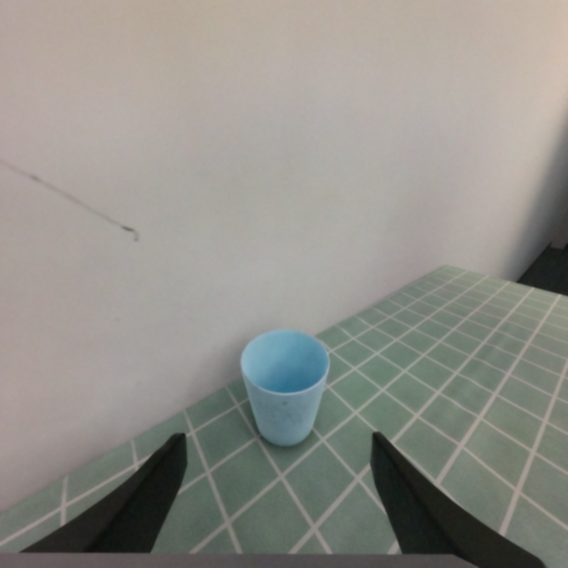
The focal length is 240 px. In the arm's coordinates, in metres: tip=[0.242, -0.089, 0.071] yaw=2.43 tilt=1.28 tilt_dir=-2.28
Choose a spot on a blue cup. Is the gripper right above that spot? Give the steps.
Blue cup: pixel (303, 362)
Where the gripper would land: (280, 519)
Error right in the picture ≈ 0.022 m
Error up in the picture ≈ 0.101 m
Picture right, in the arm's axes = (cos(yaw), sin(yaw)) = (cos(2.43), sin(2.43)) = (-0.757, 0.653)
Picture up, in the arm's axes = (-sin(yaw), cos(yaw)) = (-0.653, -0.757)
Move = error right * picture right + error up * picture up = 0.022 * (-0.757, 0.653) + 0.101 * (-0.653, -0.757) = (-0.083, -0.062) m
New position = tip + move = (0.242, -0.089) + (-0.083, -0.062) = (0.159, -0.151) m
Length of the move = sqrt((-0.083)^2 + (-0.062)^2) = 0.104 m
Lined up (within 0.02 m)? 0.104 >= 0.02, so no
